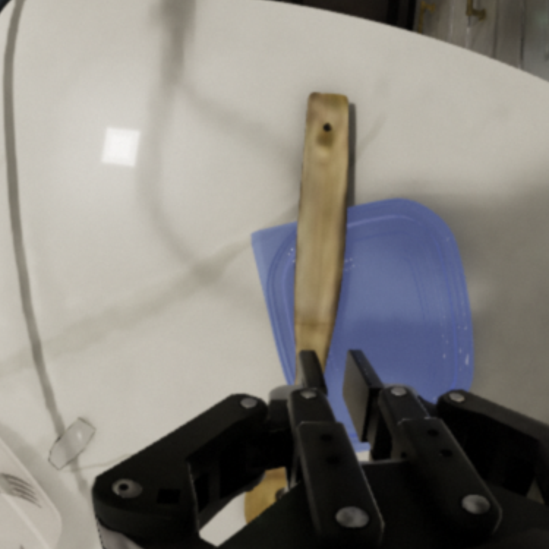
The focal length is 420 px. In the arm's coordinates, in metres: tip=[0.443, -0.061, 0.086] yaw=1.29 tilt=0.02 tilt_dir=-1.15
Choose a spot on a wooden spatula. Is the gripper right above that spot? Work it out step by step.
Wooden spatula: at (321, 258)
Where the gripper would land: (312, 319)
Offset right in the picture ≈ 0.003 m
Offset up in the picture ≈ 0.034 m
Picture right, in the arm's axes = (cos(yaw), sin(yaw)) = (cos(1.29), sin(1.29)) = (0.277, 0.961)
Picture up, in the arm's axes = (-sin(yaw), cos(yaw)) = (-0.961, 0.277)
Move = offset right × picture right + offset up × picture up = 0.003 × (0.277, 0.961) + 0.034 × (-0.961, 0.277) = (-0.032, 0.012) m
New position = tip + move = (0.443, -0.061) + (-0.032, 0.012) = (0.411, -0.049) m
Distance to move = √((-0.032)² + 0.012²) = 0.034 m
Lined up (within 0.02 m)? 0.034 ≥ 0.02, so no
